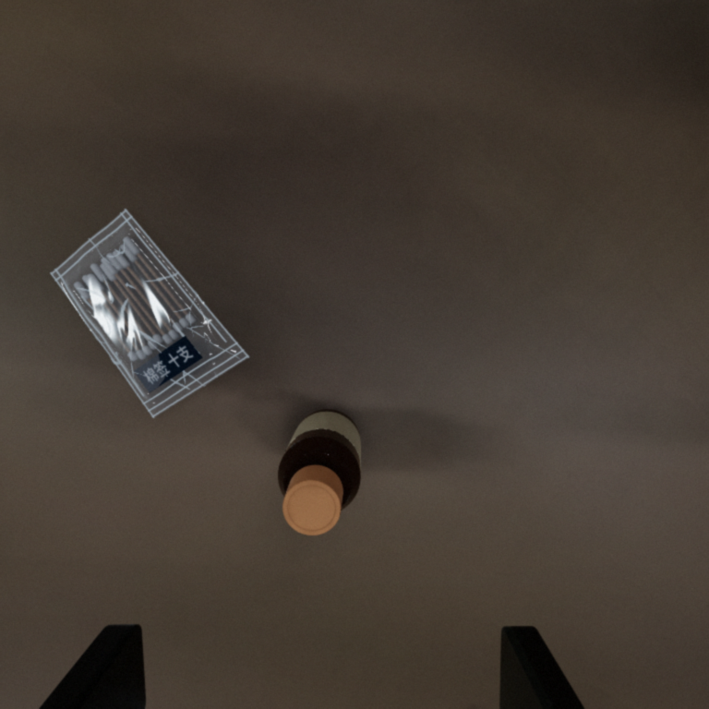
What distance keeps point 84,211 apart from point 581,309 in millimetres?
324

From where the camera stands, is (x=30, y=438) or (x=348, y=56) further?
(x=30, y=438)

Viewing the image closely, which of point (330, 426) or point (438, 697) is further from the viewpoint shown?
point (438, 697)

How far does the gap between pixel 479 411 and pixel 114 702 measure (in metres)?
0.225

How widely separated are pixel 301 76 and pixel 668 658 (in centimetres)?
47.0

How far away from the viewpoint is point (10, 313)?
0.251 m

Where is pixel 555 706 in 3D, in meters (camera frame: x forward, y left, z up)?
(0.063, -0.033, -0.058)

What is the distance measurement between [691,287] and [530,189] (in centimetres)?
12.2

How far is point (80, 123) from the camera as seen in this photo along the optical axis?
235 millimetres

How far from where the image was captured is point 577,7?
0.224 meters

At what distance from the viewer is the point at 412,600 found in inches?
10.73

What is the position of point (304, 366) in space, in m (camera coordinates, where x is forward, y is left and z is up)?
(0.253, 0.033, -0.008)

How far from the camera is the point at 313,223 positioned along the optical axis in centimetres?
24.1

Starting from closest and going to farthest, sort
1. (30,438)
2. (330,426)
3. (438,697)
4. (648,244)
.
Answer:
(330,426) → (648,244) → (30,438) → (438,697)

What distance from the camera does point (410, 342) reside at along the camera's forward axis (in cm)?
25.0

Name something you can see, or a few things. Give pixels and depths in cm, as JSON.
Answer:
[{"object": "clear packet", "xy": [120, 294], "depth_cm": 23.9}]

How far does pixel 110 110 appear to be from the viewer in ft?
0.769

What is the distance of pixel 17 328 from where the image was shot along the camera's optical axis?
0.826 feet
